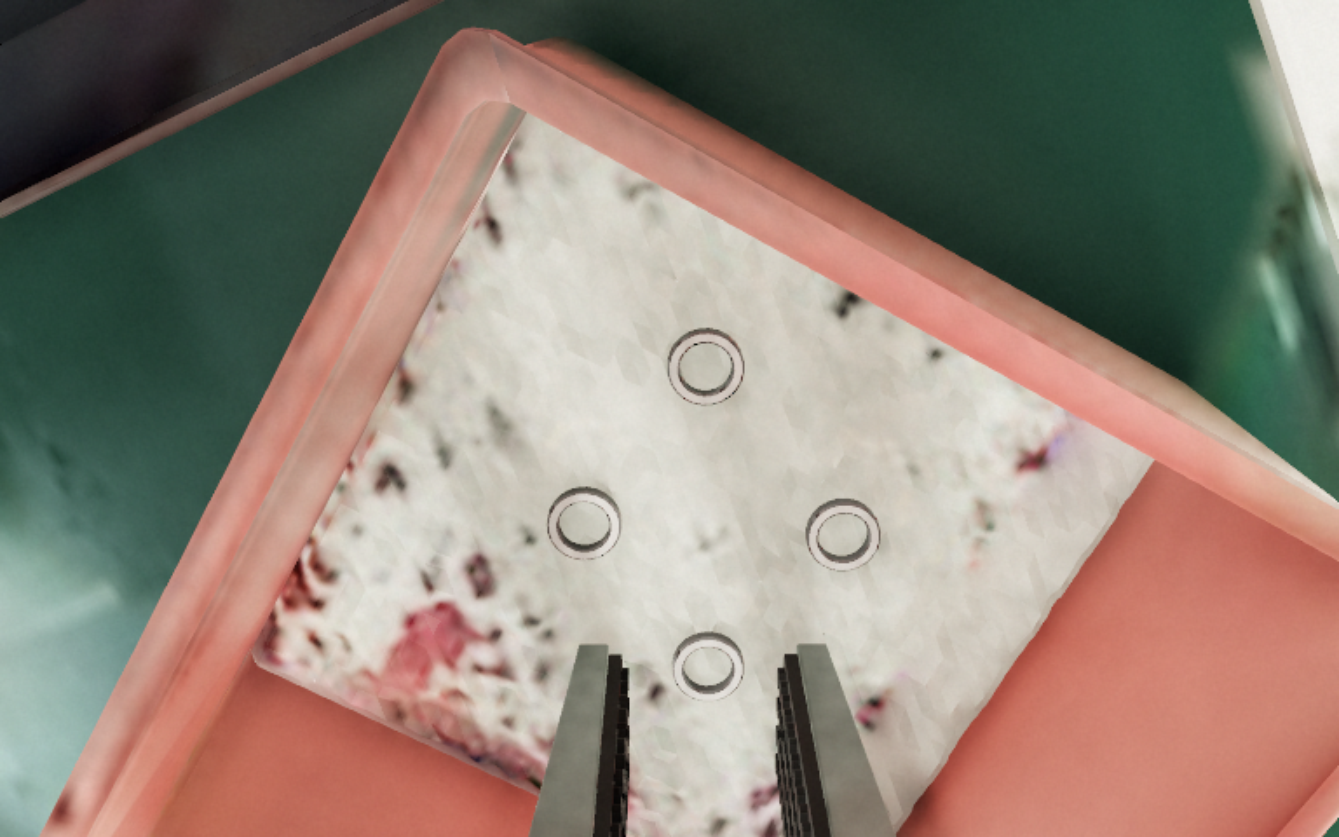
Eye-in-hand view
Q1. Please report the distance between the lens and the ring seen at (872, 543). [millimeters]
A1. The ring seen at (872, 543) sits about 211 mm away.

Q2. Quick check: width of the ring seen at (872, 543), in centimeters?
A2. Around 1.1 cm across.

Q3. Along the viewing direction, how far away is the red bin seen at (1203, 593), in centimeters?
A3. Somewhere near 18.8 cm.

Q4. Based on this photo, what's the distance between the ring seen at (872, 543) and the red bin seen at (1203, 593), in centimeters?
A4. 4.7 cm

